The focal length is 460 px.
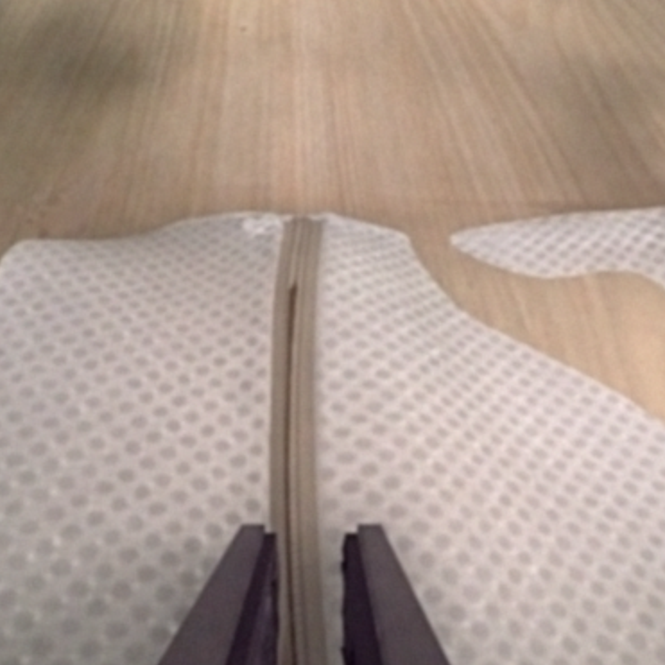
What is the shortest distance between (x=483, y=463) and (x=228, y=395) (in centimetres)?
5.4

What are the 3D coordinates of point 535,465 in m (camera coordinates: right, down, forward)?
(0.042, 0.027, 0.100)

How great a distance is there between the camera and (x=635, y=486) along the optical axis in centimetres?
10.2

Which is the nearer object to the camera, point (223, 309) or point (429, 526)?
point (429, 526)

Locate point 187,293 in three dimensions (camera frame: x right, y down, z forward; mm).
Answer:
(-37, -10, 115)

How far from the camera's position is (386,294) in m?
0.114

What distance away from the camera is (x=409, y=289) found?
0.394 feet

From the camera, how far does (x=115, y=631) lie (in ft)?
0.249

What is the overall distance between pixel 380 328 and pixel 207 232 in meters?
0.059

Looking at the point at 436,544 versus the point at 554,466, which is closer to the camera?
the point at 436,544

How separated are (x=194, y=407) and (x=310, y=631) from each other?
0.045 metres

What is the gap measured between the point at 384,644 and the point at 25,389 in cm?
8.3

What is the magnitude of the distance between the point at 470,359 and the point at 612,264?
0.056 meters

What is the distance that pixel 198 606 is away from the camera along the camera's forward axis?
0.052m

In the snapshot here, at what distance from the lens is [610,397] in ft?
0.370

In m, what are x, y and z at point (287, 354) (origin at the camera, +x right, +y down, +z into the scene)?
(-0.010, 0.004, 0.101)

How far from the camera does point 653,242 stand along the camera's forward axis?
13.2cm

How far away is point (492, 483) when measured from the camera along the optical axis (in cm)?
9.3

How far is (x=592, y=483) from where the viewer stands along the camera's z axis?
10.1cm

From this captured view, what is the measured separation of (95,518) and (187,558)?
0.018 metres

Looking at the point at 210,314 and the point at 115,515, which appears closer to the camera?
the point at 115,515
